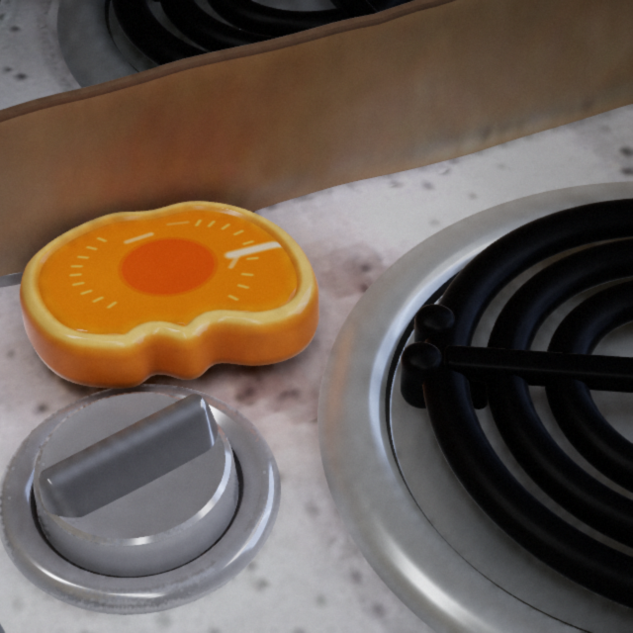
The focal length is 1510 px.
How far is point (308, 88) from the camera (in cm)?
32.9
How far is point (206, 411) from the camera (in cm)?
28.7
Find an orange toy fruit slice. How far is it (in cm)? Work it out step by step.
Location: (234, 306)
Edge pixels: (22, 316), (313, 271)
Size in pixels = √((313 - 22)² + (316 - 271)²) = 294 px
Real size ≈ 6.0 cm
Depth = focal length × real size / size in pixels = 1510 × 6.0 / 294 = 30.8 cm
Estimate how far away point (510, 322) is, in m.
0.297
